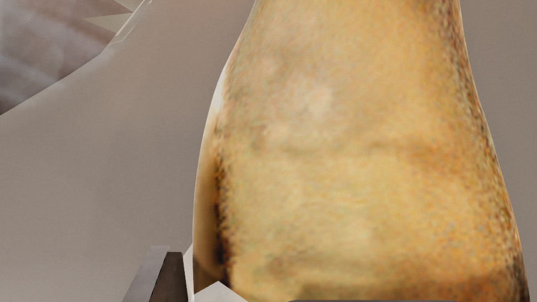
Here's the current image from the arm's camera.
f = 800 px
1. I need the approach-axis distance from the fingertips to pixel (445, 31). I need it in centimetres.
1.8 centimetres.
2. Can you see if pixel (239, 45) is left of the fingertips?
Yes.
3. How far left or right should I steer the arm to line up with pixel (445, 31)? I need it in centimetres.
Right: 1.7 centimetres.
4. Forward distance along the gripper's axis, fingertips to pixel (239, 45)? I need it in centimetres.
1.9 centimetres.
